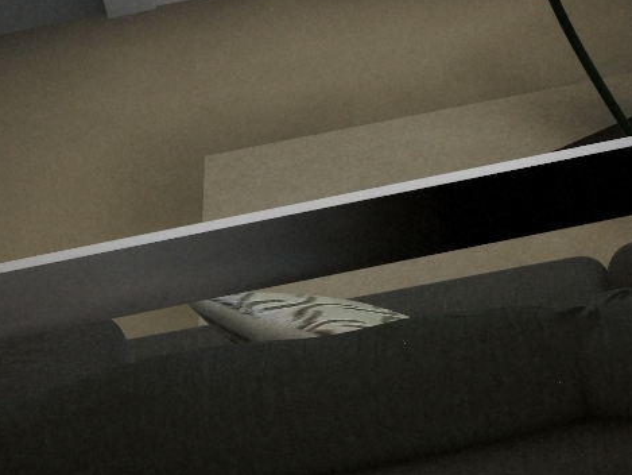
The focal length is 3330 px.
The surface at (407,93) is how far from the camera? approx. 611 centimeters
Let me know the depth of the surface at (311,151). approx. 600 centimeters
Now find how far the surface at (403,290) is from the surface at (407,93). approx. 146 centimeters
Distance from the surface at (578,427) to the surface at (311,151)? approx. 231 centimeters
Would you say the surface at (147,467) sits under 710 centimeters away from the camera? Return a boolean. true
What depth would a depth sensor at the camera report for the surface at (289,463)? approx. 375 centimeters
